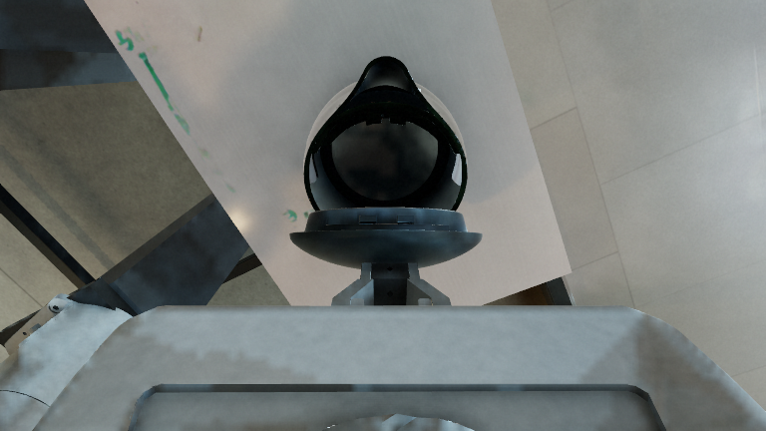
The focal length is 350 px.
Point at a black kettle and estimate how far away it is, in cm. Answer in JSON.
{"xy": [372, 181], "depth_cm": 42.9}
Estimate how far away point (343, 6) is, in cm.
38.3
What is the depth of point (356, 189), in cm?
43.1
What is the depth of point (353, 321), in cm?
12.7
